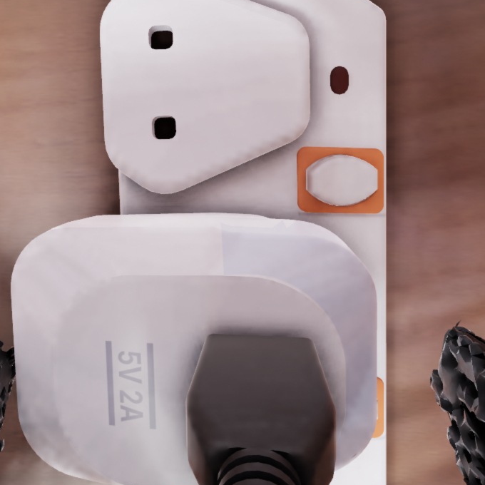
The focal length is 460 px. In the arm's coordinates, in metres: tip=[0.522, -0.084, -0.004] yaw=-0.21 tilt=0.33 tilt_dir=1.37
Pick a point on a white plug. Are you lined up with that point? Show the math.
White plug: pixel (195, 50)
Going straight down, the gripper lands at: (213, 335)
Offset right in the picture ≈ -0.001 m
Offset up in the picture ≈ 0.064 m
Picture right, in the arm's axes = (cos(yaw), sin(yaw)) = (cos(-0.21), sin(-0.21)) = (0.978, -0.208)
Picture up, in the arm's axes = (-sin(yaw), cos(yaw)) = (0.208, 0.978)
Move = offset right × picture right + offset up × picture up = -0.001 × (0.978, -0.208) + 0.064 × (0.208, 0.978) = (0.012, 0.063) m
New position = tip + move = (0.522, -0.084) + (0.012, 0.063) = (0.534, -0.021) m
Distance to move = √(0.012² + 0.063²) = 0.064 m
Lined up (within 0.02 m)? 0.064 ≥ 0.02, so no
